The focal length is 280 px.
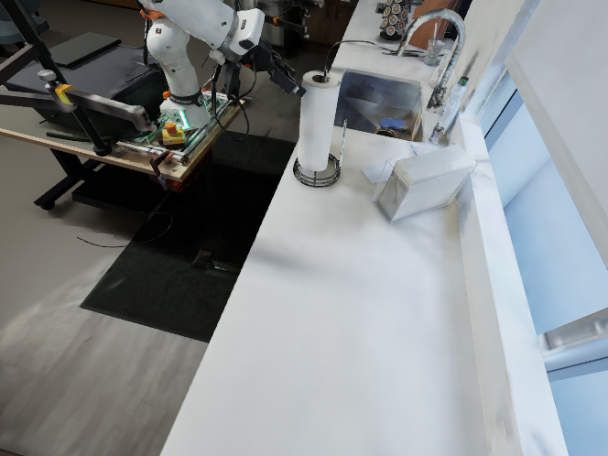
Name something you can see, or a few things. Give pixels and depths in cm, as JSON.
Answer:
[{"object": "paper towel roll", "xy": [321, 127], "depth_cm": 77.8}, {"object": "dark grey rectangular slab", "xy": [80, 46], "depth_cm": 123.5}, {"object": "clear napkin holder", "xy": [415, 198], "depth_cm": 77.2}]

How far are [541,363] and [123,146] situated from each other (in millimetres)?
1461

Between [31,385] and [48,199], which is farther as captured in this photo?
[48,199]

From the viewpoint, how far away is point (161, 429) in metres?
1.261

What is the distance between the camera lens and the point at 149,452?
3.997ft

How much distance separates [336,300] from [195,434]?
1.233 feet

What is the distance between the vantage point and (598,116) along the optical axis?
0.486 metres

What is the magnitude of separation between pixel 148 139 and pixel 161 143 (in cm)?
11.1

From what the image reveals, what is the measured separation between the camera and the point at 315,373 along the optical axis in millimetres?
608

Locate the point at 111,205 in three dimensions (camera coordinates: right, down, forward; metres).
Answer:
(-1.100, -0.137, 1.672)

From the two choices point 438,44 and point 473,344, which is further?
point 438,44

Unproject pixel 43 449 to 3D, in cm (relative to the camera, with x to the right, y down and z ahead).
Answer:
(-102.5, 87.0, 122.0)

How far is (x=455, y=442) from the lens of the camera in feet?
1.789

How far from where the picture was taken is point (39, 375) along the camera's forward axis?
1364 millimetres

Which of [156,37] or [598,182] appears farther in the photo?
[156,37]

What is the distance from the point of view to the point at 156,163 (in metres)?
1.063

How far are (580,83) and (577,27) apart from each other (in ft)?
0.531

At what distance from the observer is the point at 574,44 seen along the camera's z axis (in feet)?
1.898
